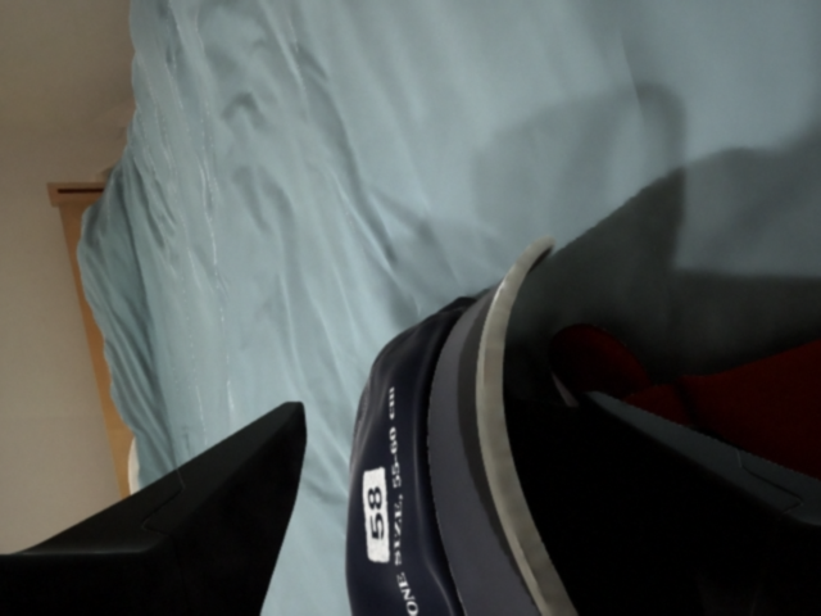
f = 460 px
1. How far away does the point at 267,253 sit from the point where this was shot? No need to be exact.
48cm
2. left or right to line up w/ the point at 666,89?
right
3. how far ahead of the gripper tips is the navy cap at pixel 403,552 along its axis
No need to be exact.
2cm
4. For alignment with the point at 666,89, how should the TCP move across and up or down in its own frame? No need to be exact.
right: 7cm, up: 8cm
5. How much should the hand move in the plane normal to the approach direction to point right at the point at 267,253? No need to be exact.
left: 15cm, down: 3cm
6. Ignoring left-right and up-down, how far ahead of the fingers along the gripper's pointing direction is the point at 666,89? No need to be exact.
5cm
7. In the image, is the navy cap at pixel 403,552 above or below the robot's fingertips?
below
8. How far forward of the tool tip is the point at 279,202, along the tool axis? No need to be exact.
37cm
